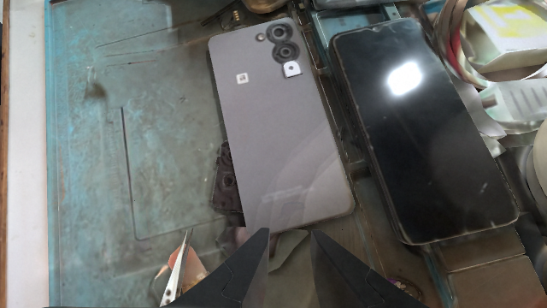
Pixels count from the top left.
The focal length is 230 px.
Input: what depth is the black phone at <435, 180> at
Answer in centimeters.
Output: 13.8 centimeters
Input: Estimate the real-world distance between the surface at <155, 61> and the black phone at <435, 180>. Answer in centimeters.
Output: 22.5 centimeters
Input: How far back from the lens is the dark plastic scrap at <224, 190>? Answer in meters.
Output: 0.159 meters
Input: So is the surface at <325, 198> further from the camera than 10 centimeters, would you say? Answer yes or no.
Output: Yes
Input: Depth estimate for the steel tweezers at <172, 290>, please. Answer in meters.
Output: 0.139 meters
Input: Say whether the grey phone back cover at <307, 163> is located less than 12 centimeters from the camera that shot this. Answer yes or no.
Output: No
